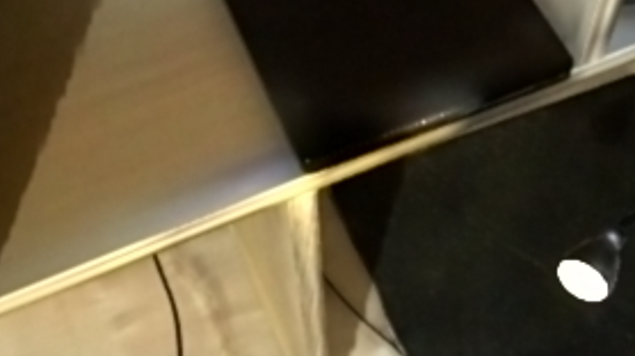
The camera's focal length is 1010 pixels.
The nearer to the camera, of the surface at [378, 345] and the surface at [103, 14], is the surface at [103, 14].
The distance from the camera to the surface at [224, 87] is 62.4 centimetres.
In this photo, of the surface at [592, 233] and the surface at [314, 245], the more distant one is the surface at [592, 233].
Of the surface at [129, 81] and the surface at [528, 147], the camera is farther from the surface at [528, 147].
